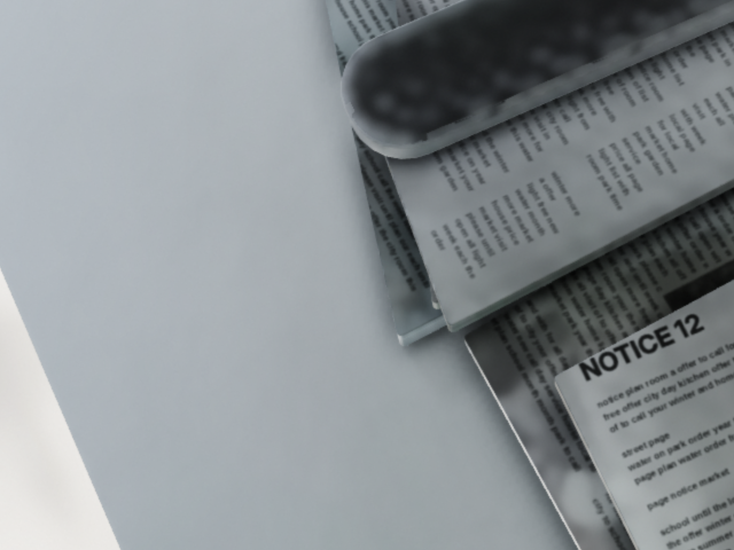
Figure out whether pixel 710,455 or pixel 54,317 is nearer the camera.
Going with pixel 710,455.
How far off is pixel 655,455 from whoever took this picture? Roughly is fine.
That's 40 cm.
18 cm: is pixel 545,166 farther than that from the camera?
yes
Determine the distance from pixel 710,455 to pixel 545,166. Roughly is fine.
Approximately 10 cm.
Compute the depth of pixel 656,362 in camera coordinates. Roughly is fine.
The camera is 41 cm from pixel 656,362.
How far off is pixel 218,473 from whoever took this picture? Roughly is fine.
About 44 cm.
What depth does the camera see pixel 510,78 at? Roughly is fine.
Its depth is about 42 cm.
